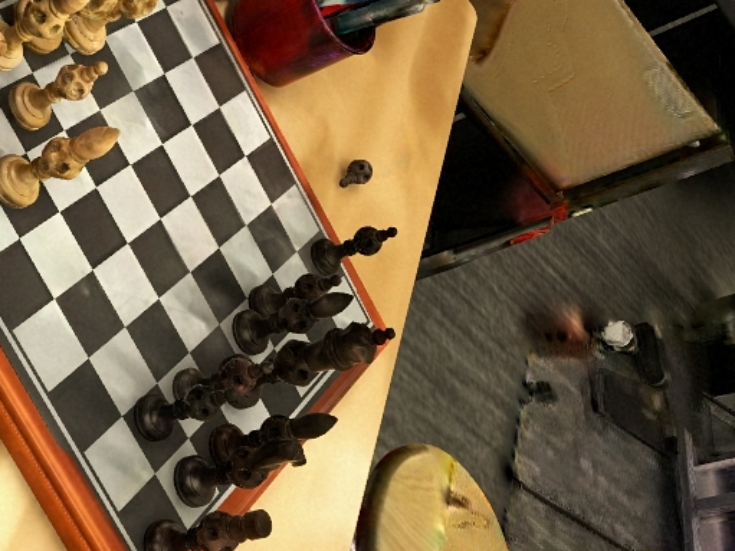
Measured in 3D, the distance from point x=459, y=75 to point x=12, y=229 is 68.2 cm.
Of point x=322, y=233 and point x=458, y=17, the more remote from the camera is point x=458, y=17.
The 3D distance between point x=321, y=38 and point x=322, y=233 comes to 14.6 cm.
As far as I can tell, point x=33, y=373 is 67.5 cm from the camera.
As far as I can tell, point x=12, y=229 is 69.2 cm from the camera.
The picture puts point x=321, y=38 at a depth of 93.5 cm.
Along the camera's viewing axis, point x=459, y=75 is 128.4 cm out.
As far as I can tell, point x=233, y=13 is 96.9 cm from the camera.
